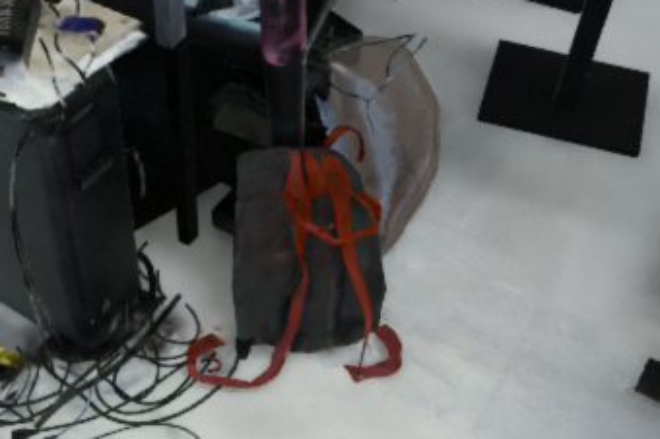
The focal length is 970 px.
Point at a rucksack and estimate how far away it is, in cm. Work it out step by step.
Pixel: (305, 255)
Opposite edges: (264, 147), (293, 353)
Apparent size = √((293 − 264)² + (353 − 147)²) = 208 px
Actual size ≈ 36.3 cm
Depth = focal length × actual size / apparent size = 970 × 36.3 / 208 = 169.3 cm
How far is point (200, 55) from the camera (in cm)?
159.8
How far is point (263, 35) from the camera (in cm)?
150.8
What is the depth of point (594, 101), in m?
2.193
